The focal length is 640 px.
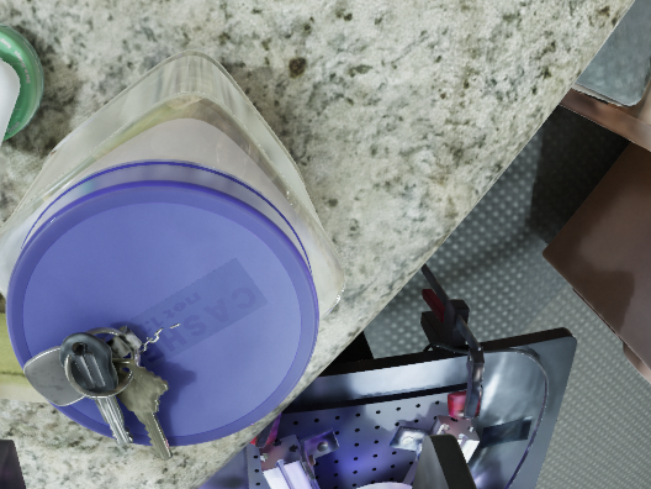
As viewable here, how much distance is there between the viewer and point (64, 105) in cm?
34.2

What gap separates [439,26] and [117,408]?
279 mm

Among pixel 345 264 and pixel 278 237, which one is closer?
pixel 278 237

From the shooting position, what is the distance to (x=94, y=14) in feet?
1.06

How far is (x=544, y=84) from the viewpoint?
1.297 feet

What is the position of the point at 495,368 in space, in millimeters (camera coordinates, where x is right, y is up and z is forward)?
(219, -158, 795)

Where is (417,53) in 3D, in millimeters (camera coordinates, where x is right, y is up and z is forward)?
(57, 112, 371)

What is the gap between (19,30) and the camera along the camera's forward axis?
318 millimetres

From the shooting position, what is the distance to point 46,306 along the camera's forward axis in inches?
8.19

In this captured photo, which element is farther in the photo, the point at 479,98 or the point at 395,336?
the point at 395,336

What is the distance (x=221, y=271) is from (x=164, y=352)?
3.9 centimetres

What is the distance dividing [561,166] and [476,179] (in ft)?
4.10

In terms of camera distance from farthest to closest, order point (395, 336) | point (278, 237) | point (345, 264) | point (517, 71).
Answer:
point (395, 336), point (345, 264), point (517, 71), point (278, 237)

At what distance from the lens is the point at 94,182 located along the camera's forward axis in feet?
0.67

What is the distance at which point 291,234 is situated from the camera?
0.23 metres

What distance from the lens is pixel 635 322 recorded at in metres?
1.19

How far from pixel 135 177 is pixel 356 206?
221 millimetres
